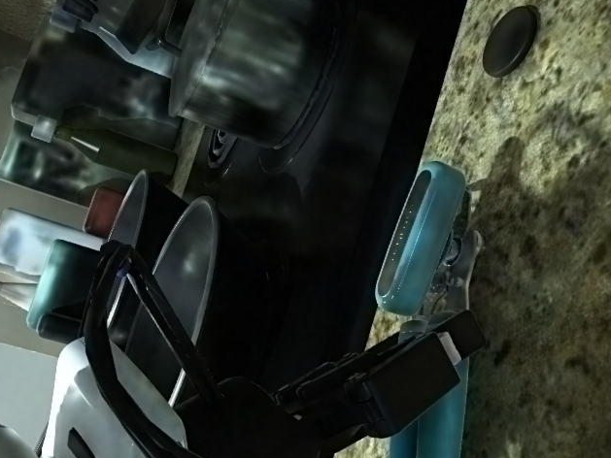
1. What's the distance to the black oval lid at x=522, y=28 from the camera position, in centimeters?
47.3 centimeters
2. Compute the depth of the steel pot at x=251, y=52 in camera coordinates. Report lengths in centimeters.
73.9 centimeters
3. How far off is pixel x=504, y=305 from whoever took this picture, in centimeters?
41.0 centimeters
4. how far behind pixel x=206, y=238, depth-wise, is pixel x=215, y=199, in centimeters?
24.8 centimeters
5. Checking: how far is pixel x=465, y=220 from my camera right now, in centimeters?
43.2 centimeters
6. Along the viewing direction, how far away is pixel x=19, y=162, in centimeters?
169.8 centimeters
